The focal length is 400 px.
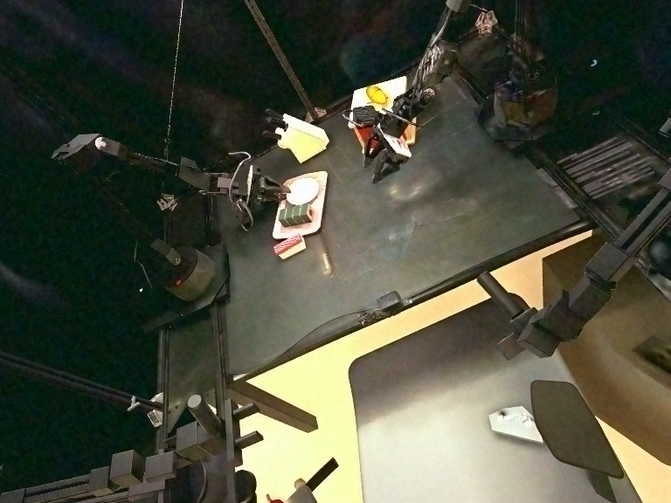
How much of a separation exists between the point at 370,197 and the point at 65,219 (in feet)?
2.538

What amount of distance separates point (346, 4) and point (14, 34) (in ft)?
2.705

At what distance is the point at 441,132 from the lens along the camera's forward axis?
3.511 ft

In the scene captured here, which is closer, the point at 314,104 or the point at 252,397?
the point at 252,397

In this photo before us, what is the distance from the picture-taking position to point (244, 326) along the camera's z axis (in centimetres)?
98.8

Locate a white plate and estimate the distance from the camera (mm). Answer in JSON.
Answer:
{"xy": [302, 187], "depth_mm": 1166}

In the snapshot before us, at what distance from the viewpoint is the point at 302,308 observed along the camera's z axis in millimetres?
945

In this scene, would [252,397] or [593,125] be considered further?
[252,397]

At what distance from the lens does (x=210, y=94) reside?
3.889 ft

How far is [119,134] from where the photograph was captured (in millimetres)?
1205

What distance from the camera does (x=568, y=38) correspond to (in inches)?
39.44

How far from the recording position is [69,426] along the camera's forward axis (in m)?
0.759

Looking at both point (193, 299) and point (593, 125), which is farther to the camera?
point (193, 299)

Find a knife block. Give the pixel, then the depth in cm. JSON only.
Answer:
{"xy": [303, 137], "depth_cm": 117.4}

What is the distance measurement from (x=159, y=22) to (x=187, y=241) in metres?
0.603

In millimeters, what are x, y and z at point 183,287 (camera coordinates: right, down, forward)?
(-386, 92, 1020)

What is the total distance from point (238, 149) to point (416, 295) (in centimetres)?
82.4

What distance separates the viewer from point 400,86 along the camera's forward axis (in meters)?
1.064

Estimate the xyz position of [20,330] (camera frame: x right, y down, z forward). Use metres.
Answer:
(-0.568, 0.143, 0.725)
